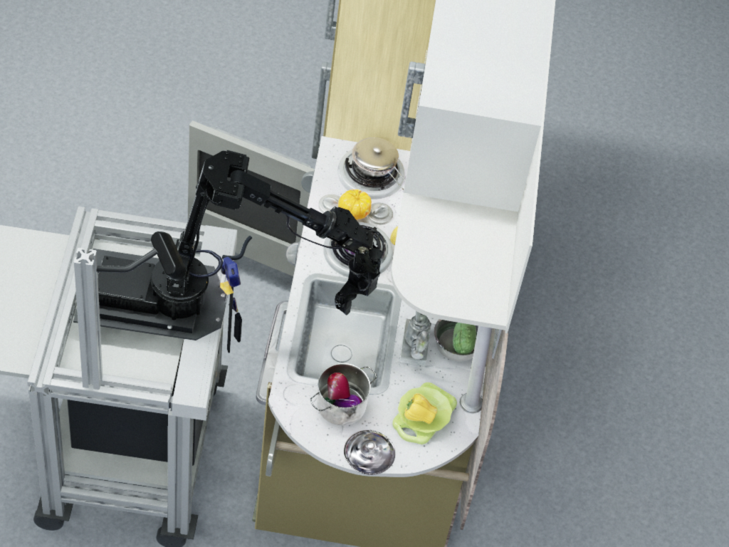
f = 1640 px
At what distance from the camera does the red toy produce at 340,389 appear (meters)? 2.9 meters
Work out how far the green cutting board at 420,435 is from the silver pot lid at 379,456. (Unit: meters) 0.1 meters
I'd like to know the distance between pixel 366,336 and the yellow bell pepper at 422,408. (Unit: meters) 0.3 meters
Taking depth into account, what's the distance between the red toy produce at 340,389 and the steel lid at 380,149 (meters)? 0.6 meters
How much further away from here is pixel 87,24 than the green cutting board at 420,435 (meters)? 1.3 meters
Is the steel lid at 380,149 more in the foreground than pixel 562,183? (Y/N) Y
